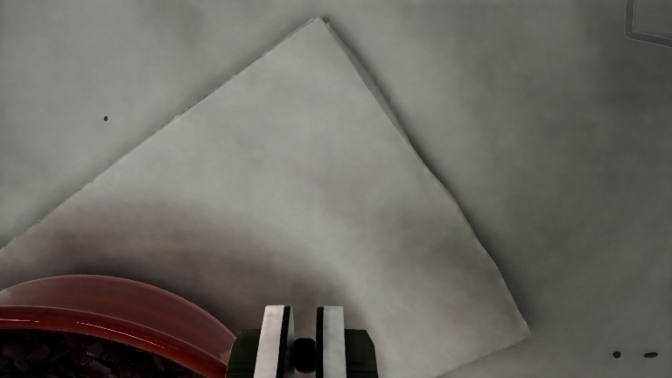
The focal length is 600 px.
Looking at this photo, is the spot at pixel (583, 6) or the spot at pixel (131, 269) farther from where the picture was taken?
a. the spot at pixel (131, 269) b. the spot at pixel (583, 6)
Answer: a
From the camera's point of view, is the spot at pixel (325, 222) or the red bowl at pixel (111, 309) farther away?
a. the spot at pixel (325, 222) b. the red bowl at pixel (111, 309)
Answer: a
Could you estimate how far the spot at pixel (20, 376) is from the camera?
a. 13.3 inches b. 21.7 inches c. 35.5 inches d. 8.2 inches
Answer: d
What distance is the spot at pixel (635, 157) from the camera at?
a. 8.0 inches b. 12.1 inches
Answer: a
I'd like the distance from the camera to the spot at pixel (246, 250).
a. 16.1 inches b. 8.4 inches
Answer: b
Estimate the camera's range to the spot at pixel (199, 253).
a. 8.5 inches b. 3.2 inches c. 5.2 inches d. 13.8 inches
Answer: a
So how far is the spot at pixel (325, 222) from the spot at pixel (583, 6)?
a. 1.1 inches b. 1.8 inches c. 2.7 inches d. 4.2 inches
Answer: d
